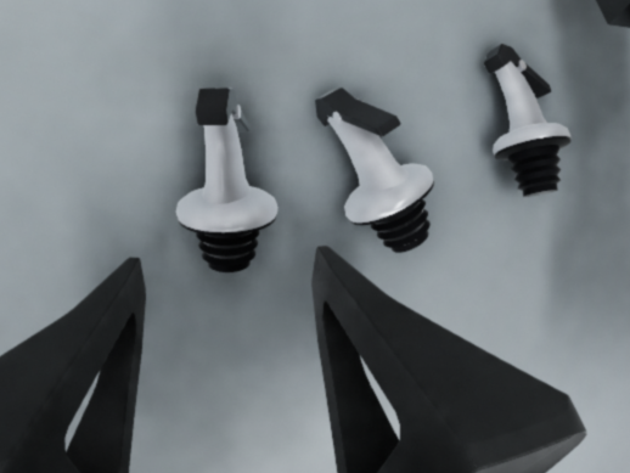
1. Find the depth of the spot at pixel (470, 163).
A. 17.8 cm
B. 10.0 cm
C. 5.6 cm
A. 17.8 cm
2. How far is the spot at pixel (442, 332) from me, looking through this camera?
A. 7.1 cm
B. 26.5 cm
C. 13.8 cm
A. 7.1 cm
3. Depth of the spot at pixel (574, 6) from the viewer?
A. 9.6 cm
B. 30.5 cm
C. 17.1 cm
C. 17.1 cm
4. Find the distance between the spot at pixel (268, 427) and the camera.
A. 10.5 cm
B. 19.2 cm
B. 19.2 cm
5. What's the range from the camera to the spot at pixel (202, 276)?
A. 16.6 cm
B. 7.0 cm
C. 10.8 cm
A. 16.6 cm
